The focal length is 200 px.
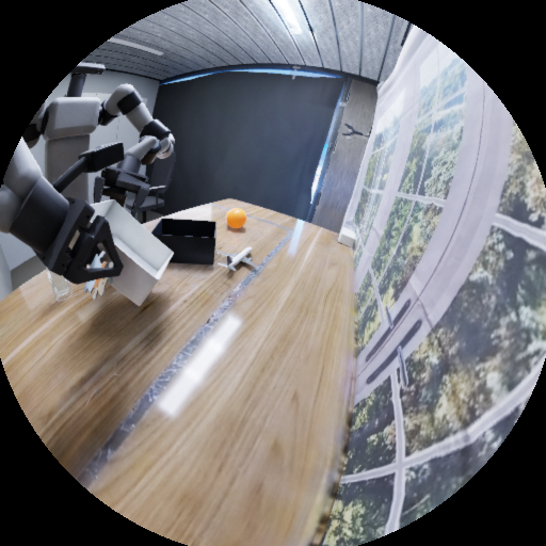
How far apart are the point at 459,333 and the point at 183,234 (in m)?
0.602

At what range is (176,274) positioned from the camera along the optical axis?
0.409 metres

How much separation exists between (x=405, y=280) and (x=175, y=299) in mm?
401

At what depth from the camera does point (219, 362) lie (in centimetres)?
26.5

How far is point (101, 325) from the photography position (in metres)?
0.239

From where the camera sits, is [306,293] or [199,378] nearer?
[199,378]

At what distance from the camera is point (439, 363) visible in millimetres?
119

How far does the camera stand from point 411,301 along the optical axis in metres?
0.212

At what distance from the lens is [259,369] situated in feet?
0.889

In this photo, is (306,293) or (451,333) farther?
(306,293)

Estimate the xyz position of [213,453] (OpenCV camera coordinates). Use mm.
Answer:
(-68, 208, 151)

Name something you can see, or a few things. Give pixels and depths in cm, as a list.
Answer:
- orange ball [233,217]: 65.7 cm
- white toy airplane [228,265]: 44.9 cm

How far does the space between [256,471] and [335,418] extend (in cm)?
13.3

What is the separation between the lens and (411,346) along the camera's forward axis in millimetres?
176

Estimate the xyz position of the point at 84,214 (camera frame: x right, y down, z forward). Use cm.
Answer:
(-15.3, -4.7, 10.3)

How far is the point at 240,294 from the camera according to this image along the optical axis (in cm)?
40.6

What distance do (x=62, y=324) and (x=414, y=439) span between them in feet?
1.693

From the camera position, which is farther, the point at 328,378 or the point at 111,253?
the point at 328,378
